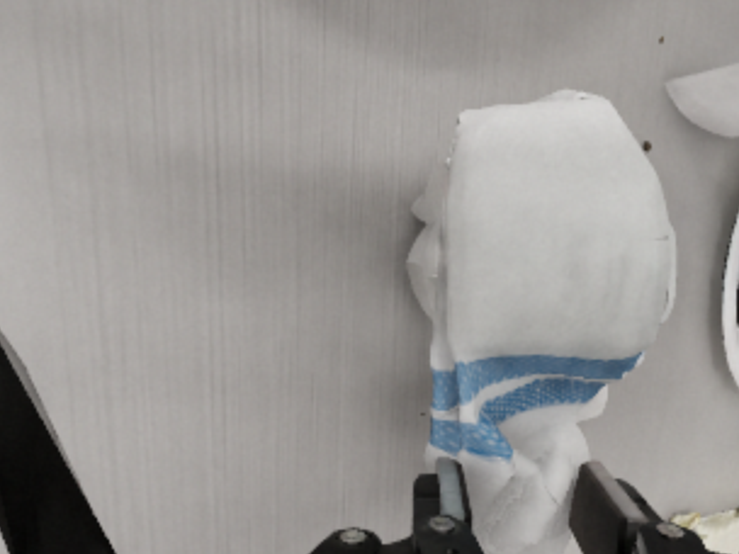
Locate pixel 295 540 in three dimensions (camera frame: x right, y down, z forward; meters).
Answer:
(-0.033, 0.123, 0.246)

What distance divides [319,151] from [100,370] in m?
0.116

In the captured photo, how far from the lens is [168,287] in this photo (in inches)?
8.38

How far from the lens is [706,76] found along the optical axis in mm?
327

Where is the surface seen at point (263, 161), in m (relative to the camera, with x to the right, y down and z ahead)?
(-0.039, -0.040, 0.228)

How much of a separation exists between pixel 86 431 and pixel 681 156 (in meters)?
0.360

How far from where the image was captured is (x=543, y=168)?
0.451 ft

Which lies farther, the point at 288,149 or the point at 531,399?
the point at 288,149

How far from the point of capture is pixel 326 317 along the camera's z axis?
9.70 inches

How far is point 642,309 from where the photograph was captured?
0.131 m

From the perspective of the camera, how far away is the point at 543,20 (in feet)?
0.964

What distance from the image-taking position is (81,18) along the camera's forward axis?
0.196 meters

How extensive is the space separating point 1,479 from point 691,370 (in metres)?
0.455

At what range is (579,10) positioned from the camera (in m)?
0.306

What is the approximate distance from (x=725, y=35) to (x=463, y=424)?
1.146 ft

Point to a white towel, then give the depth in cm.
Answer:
(584, 227), 13.1 cm
